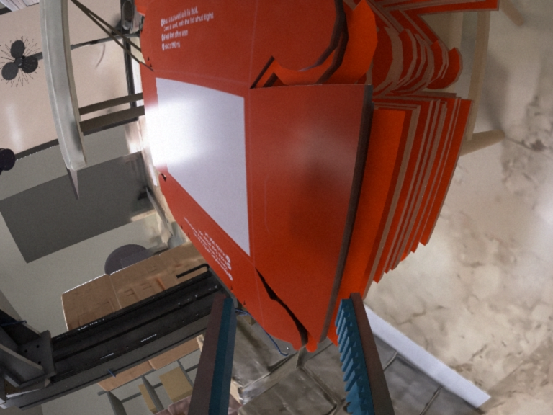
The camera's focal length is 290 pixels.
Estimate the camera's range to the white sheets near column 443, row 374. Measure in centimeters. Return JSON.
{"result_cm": 76.6}

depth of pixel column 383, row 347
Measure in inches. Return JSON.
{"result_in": 37.6}

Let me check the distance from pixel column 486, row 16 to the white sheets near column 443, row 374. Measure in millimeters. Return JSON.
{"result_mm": 1038}

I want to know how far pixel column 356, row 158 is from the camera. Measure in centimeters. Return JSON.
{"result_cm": 8.8}

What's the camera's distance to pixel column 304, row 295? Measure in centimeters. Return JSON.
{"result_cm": 14.6}

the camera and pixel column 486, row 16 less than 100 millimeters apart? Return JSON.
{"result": false}

